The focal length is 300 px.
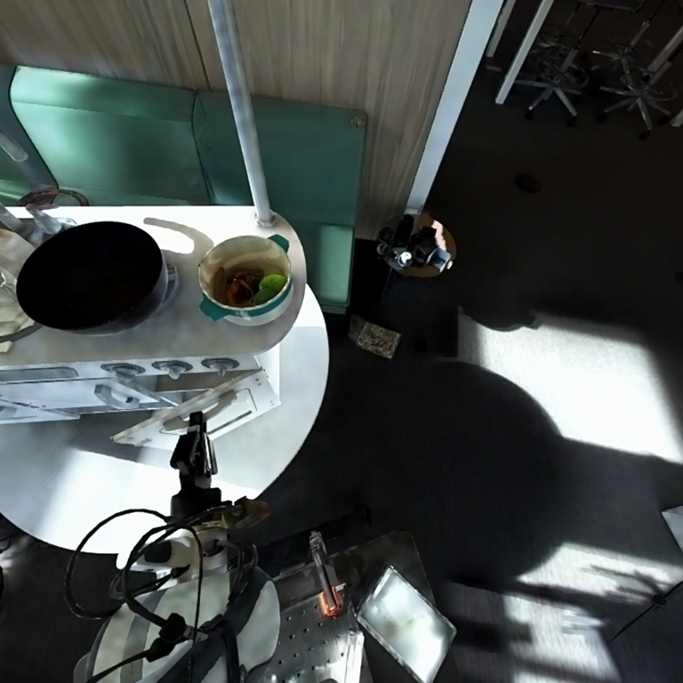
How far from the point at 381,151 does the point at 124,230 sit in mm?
1446

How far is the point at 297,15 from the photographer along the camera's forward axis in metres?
1.095

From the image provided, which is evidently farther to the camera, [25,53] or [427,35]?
[25,53]

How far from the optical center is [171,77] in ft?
4.308

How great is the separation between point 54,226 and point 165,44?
1.266 meters

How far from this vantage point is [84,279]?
0.443 m

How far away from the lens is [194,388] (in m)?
0.658

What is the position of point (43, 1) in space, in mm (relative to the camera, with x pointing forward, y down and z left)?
(1126, -1275, 1119)

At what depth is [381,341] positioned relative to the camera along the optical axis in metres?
1.762

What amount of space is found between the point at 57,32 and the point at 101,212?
1401 millimetres

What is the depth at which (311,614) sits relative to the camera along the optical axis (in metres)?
0.530

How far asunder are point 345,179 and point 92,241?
123.0cm

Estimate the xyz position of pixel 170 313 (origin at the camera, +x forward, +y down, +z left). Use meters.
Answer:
(0.471, -0.044, 0.269)

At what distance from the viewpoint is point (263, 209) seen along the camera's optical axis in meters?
0.523

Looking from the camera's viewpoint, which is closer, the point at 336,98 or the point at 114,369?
the point at 114,369

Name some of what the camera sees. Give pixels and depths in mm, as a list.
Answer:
- black wok (86, 285): 444 mm
- white pot (251, 246): 452 mm
- shallow rectangular container (430, 638): 535 mm

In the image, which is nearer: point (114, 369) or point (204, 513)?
point (204, 513)

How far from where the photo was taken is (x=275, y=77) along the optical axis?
127.6cm
